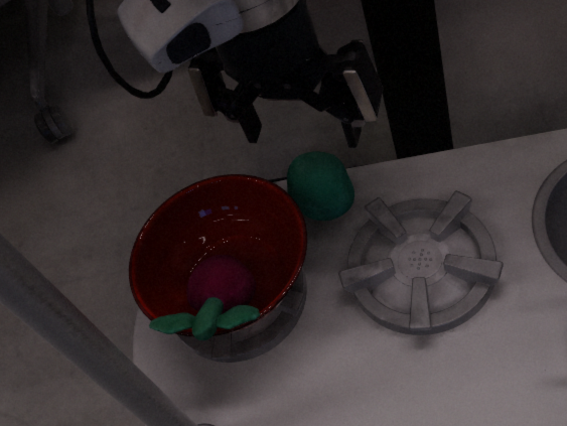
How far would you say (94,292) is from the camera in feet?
4.319

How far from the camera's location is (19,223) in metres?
1.450

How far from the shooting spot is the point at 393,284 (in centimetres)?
67.6

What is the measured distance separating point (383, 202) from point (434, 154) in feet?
0.285

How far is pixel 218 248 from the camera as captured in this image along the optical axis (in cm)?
72.3

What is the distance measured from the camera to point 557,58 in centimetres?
133.1

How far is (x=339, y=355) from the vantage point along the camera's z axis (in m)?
0.664

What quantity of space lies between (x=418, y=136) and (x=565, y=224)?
37.6cm

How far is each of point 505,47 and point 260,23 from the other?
3.176ft

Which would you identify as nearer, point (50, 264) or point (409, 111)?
point (409, 111)

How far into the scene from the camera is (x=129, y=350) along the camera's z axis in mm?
1235

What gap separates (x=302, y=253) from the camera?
0.635 m

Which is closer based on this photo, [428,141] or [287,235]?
[287,235]

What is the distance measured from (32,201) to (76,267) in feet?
0.648

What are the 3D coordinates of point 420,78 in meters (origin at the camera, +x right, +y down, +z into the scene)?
(0.172, -0.170, 0.976)

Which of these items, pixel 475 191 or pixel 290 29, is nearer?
pixel 290 29

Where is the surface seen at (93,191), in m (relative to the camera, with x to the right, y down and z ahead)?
(-0.353, -0.039, 1.445)
